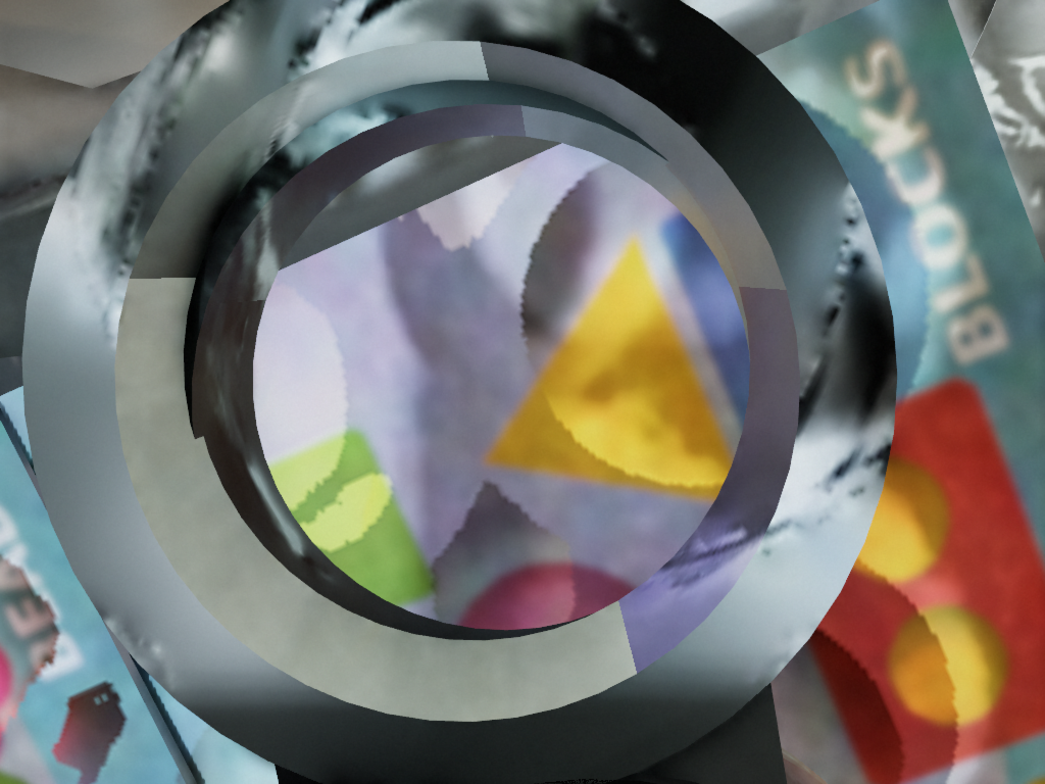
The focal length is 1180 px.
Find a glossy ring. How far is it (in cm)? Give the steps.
Pixel: (344, 708)
Endpoints: (23, 392), (895, 392)
Size in pixels = 895 - 23 = 872 px
Real size ~ 5.9 cm
Distance from the camera = focal length * real size / size in pixels = 1180 * 5.9 / 872 = 8.0 cm
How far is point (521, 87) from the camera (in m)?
0.087
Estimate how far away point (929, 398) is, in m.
0.152
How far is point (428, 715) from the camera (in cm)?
8.4
